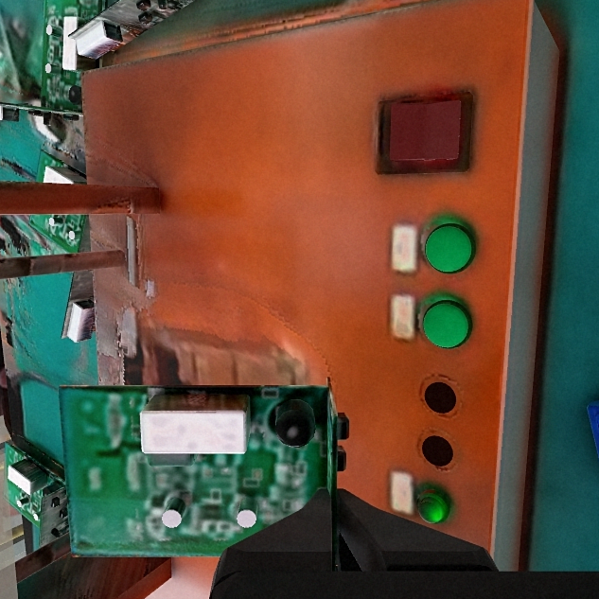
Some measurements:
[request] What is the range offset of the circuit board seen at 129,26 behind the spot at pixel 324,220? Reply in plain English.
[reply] The difference in camera distance, the circuit board seen at 129,26 minus the spot at pixel 324,220, is 12.2 cm.
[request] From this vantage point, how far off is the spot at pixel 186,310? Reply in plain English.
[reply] The estimated depth of the spot at pixel 186,310 from the camera is 23.7 cm.
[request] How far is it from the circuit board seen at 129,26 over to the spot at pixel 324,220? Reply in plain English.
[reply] The vector from the circuit board seen at 129,26 to the spot at pixel 324,220 has a length of 21.0 cm.
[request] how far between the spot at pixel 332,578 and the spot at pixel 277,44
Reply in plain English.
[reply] The straight-line distance between the spot at pixel 332,578 and the spot at pixel 277,44 is 17.5 cm.
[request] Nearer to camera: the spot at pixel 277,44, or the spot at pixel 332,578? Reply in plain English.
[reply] Measured from the camera, the closer of the spot at pixel 277,44 and the spot at pixel 332,578 is the spot at pixel 332,578.
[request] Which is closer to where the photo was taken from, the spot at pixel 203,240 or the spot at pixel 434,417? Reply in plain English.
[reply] Between the spot at pixel 434,417 and the spot at pixel 203,240, the nearer to the camera turns out to be the spot at pixel 434,417.
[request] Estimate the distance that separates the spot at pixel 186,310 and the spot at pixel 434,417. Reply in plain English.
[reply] The direct distance between the spot at pixel 186,310 and the spot at pixel 434,417 works out to 11.5 cm.
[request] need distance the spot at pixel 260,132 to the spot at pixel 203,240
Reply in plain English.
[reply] The actual distance between the spot at pixel 260,132 and the spot at pixel 203,240 is close to 5.2 cm.
